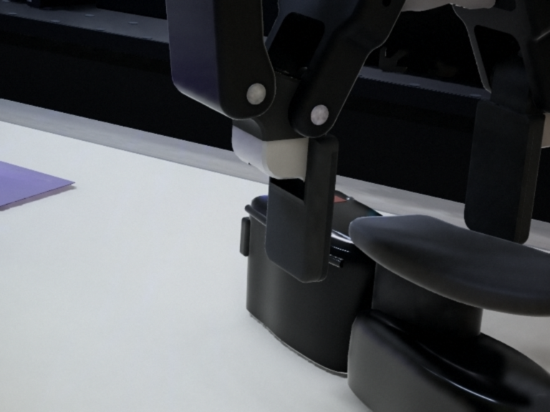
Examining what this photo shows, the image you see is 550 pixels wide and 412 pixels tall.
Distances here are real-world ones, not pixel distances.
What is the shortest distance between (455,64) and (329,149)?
318 mm

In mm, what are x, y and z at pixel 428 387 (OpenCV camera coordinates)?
(37, 44, 293)

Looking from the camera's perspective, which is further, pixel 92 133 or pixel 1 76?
pixel 1 76

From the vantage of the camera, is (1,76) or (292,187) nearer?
(292,187)

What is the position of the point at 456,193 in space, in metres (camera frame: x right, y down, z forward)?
(0.087, -0.006, 0.581)

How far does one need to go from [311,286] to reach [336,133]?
27.3cm

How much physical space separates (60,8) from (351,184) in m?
0.277

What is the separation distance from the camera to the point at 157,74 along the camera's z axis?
64.9 cm

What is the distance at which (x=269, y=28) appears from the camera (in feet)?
2.200

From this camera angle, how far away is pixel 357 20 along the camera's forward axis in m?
0.276

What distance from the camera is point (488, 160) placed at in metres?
0.338

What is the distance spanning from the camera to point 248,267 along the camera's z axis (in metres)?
0.372

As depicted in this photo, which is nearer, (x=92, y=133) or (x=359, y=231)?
(x=359, y=231)

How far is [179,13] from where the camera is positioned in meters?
0.276

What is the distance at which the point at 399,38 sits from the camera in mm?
591

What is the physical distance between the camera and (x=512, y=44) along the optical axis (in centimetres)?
33.7

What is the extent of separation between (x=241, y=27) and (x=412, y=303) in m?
0.093
